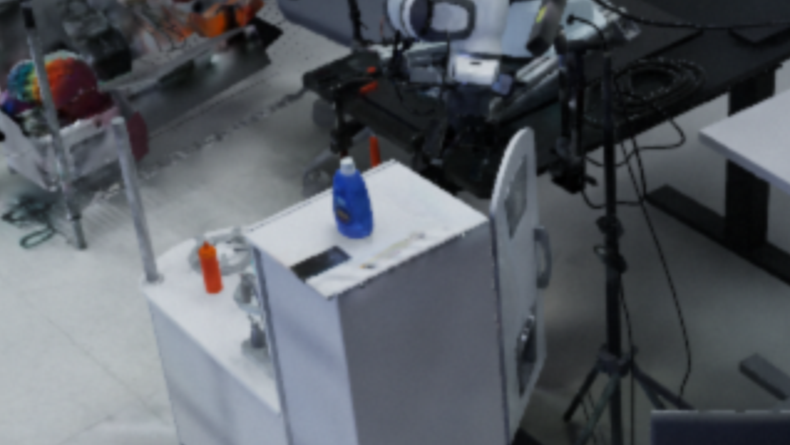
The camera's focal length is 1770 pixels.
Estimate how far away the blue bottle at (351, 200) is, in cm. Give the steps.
Physical size ~ 10.4 cm
Edge pixels: (348, 174), (356, 238)
Size in pixels = sqrt((356 - 348)**2 + (238 - 174)**2) = 64 px
Distance from the camera = focal length * physical size / size in pixels = 1770 * 10.4 / 64 = 287.6 cm
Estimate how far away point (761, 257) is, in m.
3.942
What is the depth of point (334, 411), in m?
2.900
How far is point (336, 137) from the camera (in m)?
3.381
